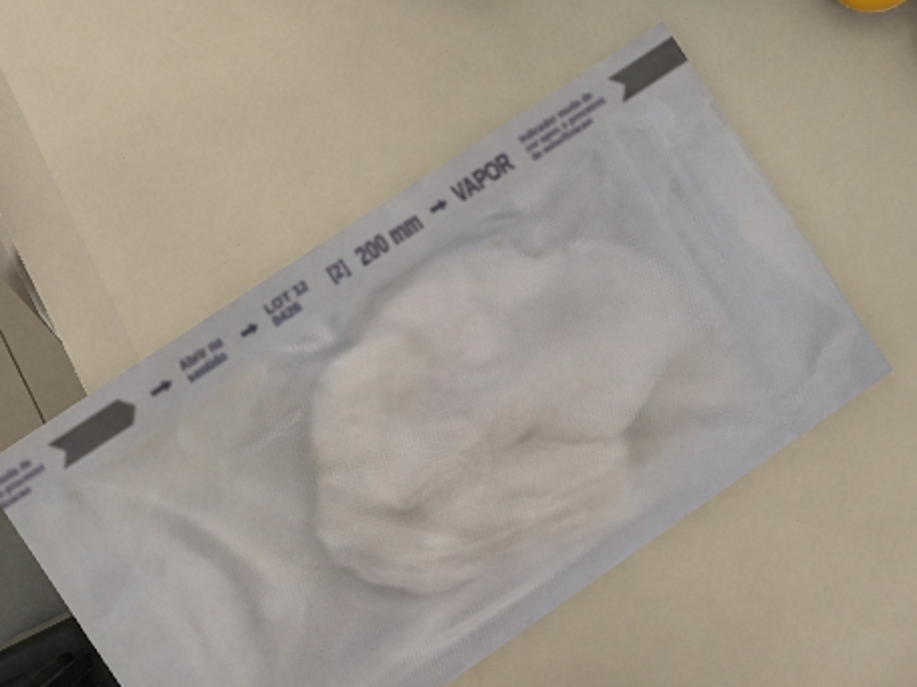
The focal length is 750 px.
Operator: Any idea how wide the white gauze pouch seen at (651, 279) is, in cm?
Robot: My estimate is 9.5cm.
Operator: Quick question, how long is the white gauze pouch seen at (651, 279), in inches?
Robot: About 7.1in.
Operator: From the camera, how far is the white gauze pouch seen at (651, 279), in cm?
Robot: That's 16.3cm.
